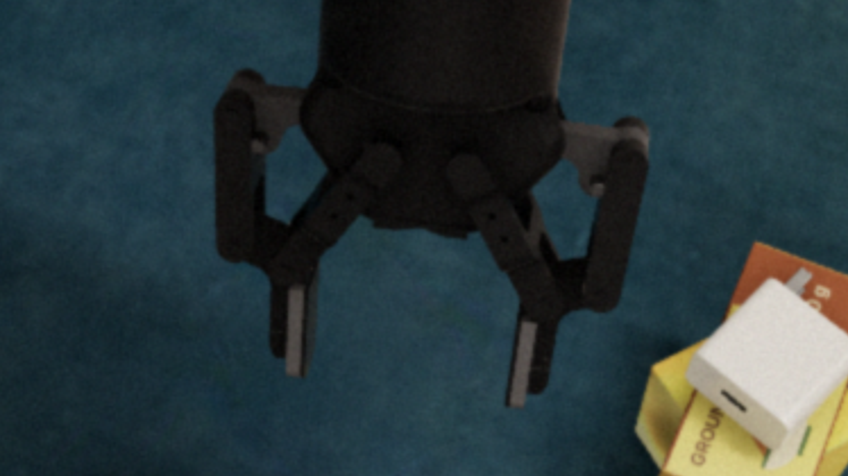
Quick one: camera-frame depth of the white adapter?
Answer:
About 64.1 centimetres.
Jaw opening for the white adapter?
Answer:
About 5.6 centimetres.
